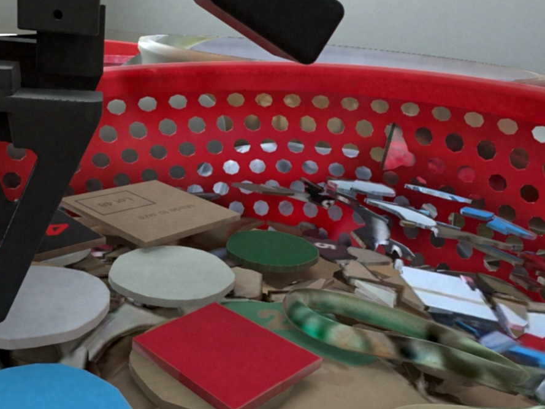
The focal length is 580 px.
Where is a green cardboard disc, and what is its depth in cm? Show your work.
Position in the image: (257, 244)
Opposite edges: (226, 245), (318, 257)
Size in pixels = sqrt((318 - 226)^2 + (257 - 245)^2) = 93 px
Physical size ≈ 4.9 cm
Distance from the camera = focal length * physical size / size in pixels = 580 * 4.9 / 93 = 30.6 cm
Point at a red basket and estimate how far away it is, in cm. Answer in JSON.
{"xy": [451, 87], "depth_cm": 34.1}
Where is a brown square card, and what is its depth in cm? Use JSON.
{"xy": [141, 222], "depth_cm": 30.2}
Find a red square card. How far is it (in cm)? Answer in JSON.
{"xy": [251, 374], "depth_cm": 18.3}
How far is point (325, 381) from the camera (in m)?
0.203
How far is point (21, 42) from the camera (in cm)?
22.0
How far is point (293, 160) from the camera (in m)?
0.390
